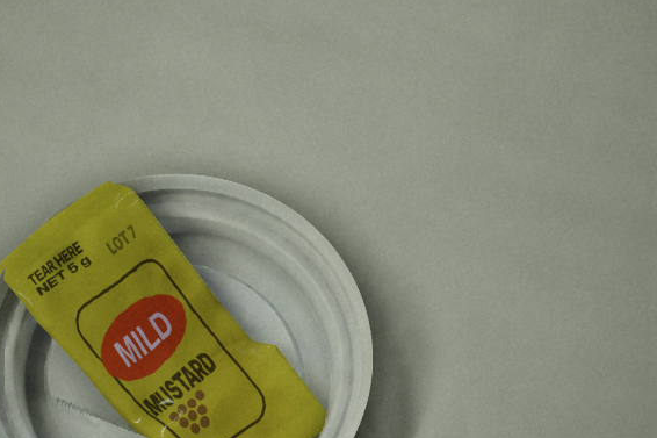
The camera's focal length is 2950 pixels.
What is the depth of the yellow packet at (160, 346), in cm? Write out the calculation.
Actual span: about 3.6 cm
Edges: (105, 398), (215, 296)
Apparent span = sqrt((215 - 105)^2 + (398 - 296)^2) = 150 px
Distance = focal length * actual span / apparent span = 2950 * 3.6 / 150 = 70.8 cm
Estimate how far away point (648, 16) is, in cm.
74.7
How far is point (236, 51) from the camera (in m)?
0.743
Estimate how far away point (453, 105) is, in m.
0.739
